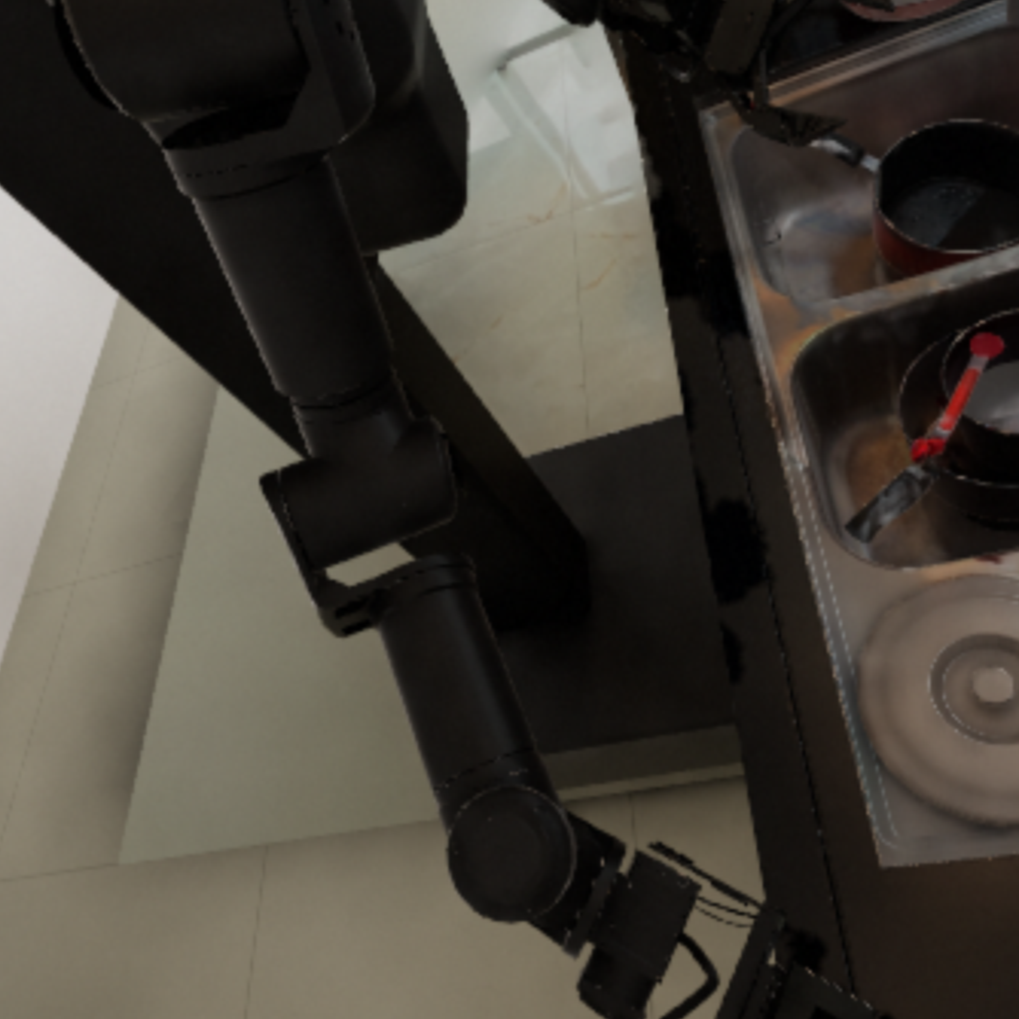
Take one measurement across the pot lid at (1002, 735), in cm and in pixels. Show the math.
True size ~ 18.6 cm
Edge pixels: (1002, 577), (1002, 826)
Size in pixels = 826 - 577 = 249 px
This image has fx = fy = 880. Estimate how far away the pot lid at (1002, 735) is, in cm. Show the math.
Distance = focal length * true size / size in pixels = 880 * 18.6 / 249 = 65.7 cm
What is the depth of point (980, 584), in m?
0.691
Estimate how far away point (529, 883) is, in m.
0.503
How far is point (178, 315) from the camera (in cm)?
86.1
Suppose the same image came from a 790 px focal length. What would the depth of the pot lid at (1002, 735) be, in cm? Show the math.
Distance = focal length * true size / size in pixels = 790 * 18.6 / 249 = 59.0 cm
